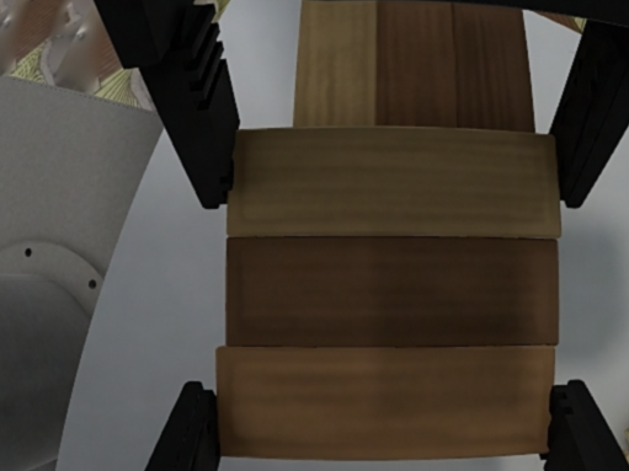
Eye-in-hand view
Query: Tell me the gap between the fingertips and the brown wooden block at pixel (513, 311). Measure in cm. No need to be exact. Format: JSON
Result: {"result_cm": 3}
